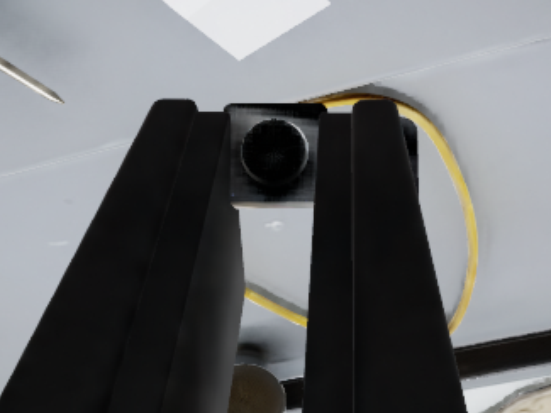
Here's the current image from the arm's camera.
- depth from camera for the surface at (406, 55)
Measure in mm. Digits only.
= 129
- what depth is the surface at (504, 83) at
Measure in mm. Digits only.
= 134
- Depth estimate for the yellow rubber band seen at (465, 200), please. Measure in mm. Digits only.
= 150
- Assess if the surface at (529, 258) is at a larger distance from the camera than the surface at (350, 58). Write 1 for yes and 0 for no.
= 1
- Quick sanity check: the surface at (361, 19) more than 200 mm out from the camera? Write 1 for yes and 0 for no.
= 0
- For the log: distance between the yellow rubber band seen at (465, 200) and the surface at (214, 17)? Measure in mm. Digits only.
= 57
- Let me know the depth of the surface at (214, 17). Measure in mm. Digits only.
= 122
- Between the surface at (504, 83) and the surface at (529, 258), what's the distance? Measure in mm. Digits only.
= 45
